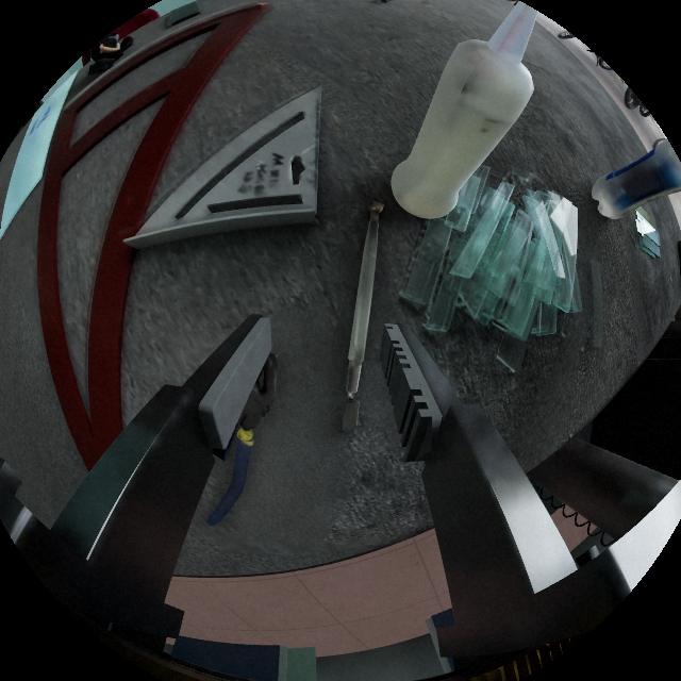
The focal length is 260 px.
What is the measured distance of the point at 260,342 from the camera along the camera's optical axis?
0.07 metres

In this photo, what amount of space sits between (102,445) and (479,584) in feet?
1.07

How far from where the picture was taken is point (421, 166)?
14.4 centimetres

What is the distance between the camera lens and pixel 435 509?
3.7cm

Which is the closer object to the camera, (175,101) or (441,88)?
(441,88)

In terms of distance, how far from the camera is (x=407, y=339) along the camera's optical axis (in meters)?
0.07

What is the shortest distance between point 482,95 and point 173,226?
0.771 ft

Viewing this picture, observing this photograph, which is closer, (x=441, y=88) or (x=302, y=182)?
(x=441, y=88)

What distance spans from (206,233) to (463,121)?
203mm

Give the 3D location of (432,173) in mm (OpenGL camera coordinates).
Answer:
(61, 110, -143)

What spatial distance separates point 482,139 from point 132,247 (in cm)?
28.5

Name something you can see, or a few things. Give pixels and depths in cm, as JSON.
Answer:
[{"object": "cream squeeze glue bottle", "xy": [475, 110], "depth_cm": 8.0}, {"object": "glass cutter", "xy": [360, 330], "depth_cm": 18.8}, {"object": "blue handled pliers", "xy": [259, 411], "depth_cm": 18.2}, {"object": "grey speed square", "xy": [268, 181], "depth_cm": 18.5}, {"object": "glass strip", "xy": [484, 231], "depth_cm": 18.3}, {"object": "white water bottle", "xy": [610, 210], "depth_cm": 18.6}]

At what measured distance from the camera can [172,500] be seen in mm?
29

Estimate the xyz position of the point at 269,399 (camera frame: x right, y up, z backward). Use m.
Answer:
(-0.051, -0.043, -0.183)

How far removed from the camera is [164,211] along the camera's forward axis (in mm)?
181

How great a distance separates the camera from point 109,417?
18.5cm

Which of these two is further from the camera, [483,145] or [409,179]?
[409,179]

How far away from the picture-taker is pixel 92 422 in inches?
7.25
